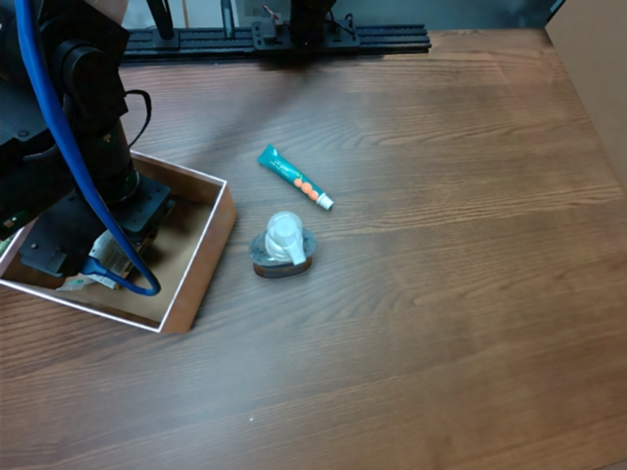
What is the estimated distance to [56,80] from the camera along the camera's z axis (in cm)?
17.6

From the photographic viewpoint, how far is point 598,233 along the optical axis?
1.721ft

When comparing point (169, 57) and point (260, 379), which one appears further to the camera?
point (169, 57)

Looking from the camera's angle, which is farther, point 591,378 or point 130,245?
point 591,378

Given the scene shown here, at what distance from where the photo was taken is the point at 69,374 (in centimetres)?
37.2

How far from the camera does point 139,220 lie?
1.027 ft

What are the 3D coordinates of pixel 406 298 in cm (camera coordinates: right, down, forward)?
(14.2, 9.6, 45.0)

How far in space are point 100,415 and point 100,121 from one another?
356 millimetres

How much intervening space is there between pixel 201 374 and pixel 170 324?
0.348ft

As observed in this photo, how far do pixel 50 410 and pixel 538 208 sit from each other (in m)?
0.784

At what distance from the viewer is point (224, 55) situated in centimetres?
54.8

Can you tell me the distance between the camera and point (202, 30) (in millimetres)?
545

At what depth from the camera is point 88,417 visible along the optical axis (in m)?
0.360

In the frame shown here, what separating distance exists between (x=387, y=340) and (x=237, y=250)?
25.6 cm

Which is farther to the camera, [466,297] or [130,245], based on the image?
[466,297]

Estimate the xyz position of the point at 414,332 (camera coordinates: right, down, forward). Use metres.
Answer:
(0.148, 0.144, 0.435)

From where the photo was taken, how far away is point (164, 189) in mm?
337

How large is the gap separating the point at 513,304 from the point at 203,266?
0.468 m

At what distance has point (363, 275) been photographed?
0.454m

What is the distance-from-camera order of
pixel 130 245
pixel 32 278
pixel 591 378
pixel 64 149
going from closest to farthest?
pixel 64 149, pixel 130 245, pixel 32 278, pixel 591 378

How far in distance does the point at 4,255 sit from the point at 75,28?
0.271 metres

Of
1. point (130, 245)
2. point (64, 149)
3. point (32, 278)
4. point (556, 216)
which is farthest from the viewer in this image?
point (556, 216)

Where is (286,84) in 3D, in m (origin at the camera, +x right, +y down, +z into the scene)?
(-0.050, -0.281, 0.552)
